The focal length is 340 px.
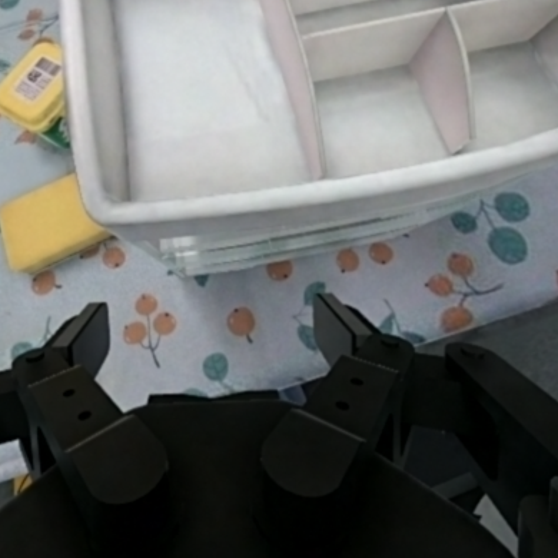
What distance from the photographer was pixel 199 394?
0.319 m

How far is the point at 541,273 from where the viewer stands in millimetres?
375

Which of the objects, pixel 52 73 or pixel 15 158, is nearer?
pixel 52 73

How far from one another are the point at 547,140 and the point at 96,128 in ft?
0.540

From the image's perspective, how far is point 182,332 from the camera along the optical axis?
319 mm

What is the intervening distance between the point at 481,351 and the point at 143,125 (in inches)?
5.65

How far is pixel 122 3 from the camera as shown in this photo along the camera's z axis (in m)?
0.136

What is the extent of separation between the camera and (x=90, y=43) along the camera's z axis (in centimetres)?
10.0

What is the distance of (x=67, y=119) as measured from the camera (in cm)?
9.5

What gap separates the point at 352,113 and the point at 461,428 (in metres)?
0.118

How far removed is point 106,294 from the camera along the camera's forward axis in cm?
30.9

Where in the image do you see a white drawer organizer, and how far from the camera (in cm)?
[484, 12], 13.4 cm

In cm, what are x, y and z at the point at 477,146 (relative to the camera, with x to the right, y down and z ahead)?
(8.0, -6.1, 15.6)

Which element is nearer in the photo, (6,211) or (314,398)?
(314,398)

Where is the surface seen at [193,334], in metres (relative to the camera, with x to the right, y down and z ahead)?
(-0.086, 0.042, 0.321)

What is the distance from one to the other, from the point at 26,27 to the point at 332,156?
47.3 centimetres

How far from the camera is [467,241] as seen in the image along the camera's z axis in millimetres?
368

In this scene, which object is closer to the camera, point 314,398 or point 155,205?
point 314,398
